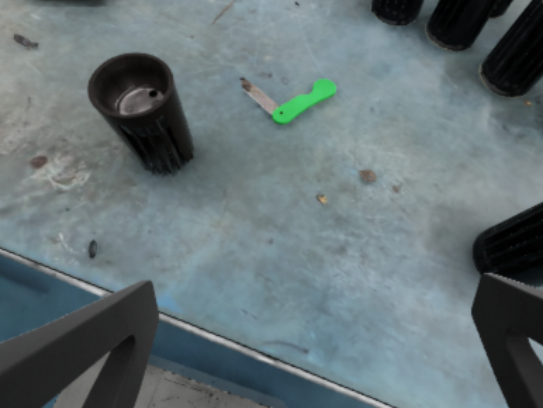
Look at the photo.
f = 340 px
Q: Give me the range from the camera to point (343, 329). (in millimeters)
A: 225
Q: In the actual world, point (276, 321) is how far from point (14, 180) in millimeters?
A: 222
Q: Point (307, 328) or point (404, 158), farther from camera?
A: point (404, 158)
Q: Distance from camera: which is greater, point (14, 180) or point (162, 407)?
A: point (162, 407)
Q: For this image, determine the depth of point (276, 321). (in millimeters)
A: 228
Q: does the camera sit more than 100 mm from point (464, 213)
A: Yes
